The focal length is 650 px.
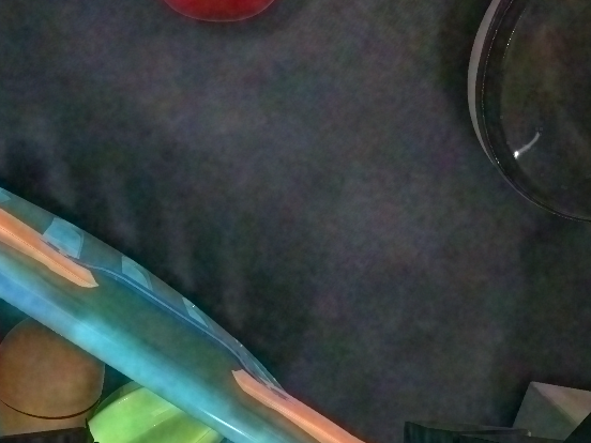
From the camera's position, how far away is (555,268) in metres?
0.33

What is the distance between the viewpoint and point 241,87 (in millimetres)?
276

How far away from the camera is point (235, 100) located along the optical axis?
0.28 meters

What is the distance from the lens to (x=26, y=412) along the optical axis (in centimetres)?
25.5

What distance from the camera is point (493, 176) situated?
1.008ft

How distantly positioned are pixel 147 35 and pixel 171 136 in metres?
0.04

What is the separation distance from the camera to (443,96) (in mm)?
292

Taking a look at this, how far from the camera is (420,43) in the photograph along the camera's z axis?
11.13 inches

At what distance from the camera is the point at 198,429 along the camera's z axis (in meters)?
0.28

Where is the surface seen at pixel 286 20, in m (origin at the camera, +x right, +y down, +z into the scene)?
(-0.004, -0.084, 0.271)

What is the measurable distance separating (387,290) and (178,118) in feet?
0.42

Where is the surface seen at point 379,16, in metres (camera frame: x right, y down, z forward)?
(0.035, -0.087, 0.276)
